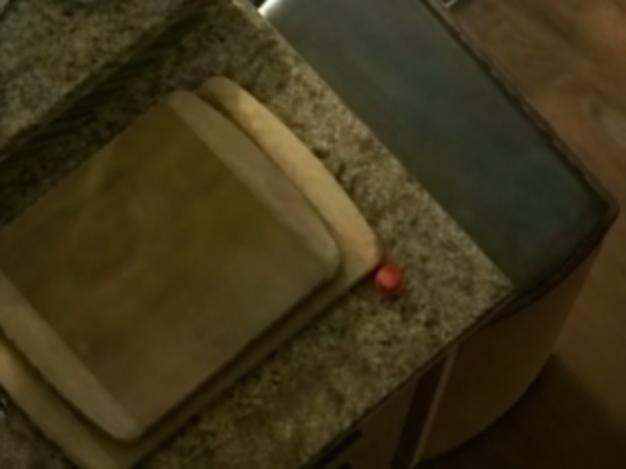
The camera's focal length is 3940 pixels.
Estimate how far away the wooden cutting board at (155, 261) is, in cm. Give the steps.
Physical span ~ 36.6 cm
Opposite edges: (31, 367), (272, 163)
Span in pixels = sqrt((272 - 31)**2 + (367 - 163)**2) = 316 px
Depth = focal length * physical span / span in pixels = 3940 * 36.6 / 316 = 456.3 cm
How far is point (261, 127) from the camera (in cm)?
453.2
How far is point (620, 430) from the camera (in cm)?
527.3
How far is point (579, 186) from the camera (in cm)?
472.4
